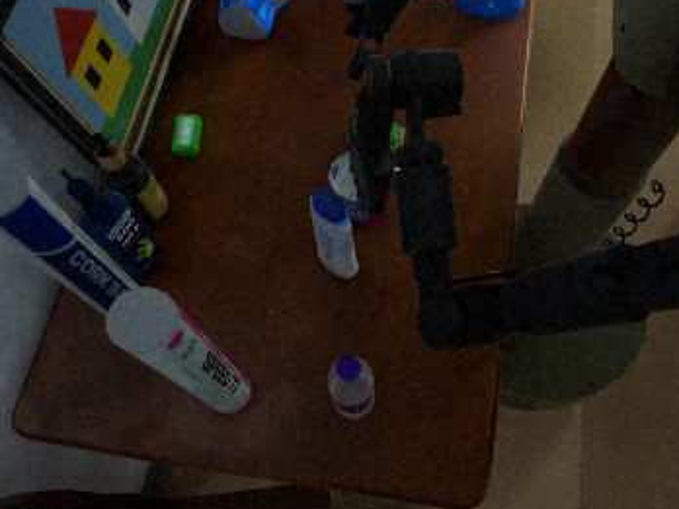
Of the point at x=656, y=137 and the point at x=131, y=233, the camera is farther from the point at x=131, y=233.
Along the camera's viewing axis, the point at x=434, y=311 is 64.7 cm out.
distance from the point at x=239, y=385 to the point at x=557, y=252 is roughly 64.7 cm
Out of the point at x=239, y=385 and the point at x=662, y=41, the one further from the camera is the point at x=239, y=385.
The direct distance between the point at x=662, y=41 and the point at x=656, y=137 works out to 23.6 cm.
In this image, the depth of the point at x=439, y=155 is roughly 64.4 cm.
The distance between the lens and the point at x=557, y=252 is 108.7 cm.
